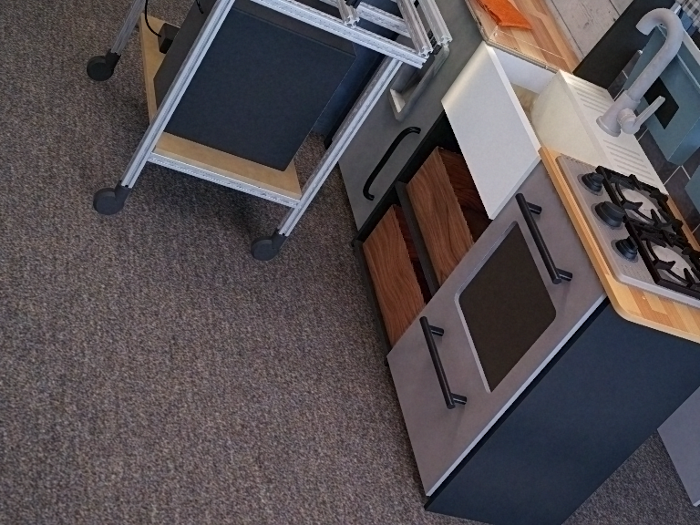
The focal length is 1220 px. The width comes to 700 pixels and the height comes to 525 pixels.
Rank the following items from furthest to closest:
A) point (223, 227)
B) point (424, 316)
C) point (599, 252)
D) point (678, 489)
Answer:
point (678, 489) → point (223, 227) → point (424, 316) → point (599, 252)

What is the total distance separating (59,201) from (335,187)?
0.71 m

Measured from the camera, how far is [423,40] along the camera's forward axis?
2.05 meters

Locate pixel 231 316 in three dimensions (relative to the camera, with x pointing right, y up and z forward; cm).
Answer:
(-20.6, -9.5, 213.8)

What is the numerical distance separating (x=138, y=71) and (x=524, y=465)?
46.72 inches

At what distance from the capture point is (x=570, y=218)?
1882 mm

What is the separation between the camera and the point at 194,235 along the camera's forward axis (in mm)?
2255

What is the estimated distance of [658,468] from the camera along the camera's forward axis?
8.177ft

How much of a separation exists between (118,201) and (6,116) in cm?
28.6

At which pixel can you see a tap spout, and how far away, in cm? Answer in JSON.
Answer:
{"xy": [645, 82], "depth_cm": 213.2}

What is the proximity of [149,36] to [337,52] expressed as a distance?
0.46 metres

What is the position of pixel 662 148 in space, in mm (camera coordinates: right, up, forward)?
(540, 198, 2114)

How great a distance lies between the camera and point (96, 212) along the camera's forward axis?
215.3 centimetres

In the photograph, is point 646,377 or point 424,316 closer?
point 646,377

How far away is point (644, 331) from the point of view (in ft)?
5.97

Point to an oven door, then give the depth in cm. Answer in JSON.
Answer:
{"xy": [538, 292], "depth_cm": 191.6}

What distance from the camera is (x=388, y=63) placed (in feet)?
6.73

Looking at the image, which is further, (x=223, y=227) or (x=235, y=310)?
(x=223, y=227)

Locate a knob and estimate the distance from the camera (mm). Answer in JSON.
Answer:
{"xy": [606, 211], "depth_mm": 1869}

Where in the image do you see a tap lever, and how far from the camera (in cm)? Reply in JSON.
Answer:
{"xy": [627, 122], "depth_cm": 213.3}

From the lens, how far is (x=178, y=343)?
201.5 centimetres
